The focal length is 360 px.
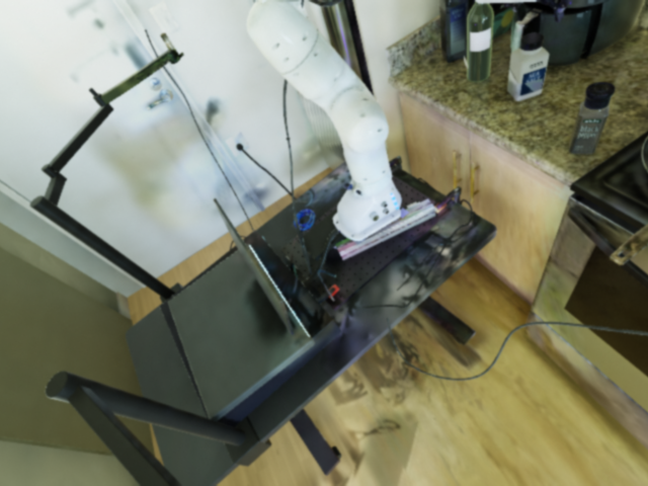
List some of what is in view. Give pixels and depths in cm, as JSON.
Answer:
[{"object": "sea salt container", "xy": [531, 47], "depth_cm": 97.4}, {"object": "glass bottle", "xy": [478, 66], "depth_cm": 115.5}, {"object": "dark rectangular panel", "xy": [239, 331], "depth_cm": 92.4}, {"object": "pepper container", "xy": [588, 124], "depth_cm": 84.6}]

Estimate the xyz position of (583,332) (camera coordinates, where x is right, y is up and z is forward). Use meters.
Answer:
(0.820, -0.283, 1.130)

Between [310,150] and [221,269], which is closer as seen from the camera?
[221,269]

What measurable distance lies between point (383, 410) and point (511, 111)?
1.270 m

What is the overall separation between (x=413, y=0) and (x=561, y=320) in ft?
3.954

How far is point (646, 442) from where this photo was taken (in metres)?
1.187

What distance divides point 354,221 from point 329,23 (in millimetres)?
706

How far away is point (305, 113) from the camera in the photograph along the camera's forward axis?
2.233 metres

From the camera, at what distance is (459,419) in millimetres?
1461

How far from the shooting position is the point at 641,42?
3.537 feet

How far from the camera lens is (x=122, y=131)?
179.5cm

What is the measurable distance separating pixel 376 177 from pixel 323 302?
382 millimetres

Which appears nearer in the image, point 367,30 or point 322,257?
point 322,257

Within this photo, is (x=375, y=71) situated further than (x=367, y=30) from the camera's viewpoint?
Yes

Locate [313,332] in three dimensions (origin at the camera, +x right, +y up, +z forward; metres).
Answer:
(-0.027, -0.224, 0.890)

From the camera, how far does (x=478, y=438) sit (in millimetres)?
1405

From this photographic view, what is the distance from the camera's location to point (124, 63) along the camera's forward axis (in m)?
1.625

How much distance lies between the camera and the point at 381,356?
1.702m
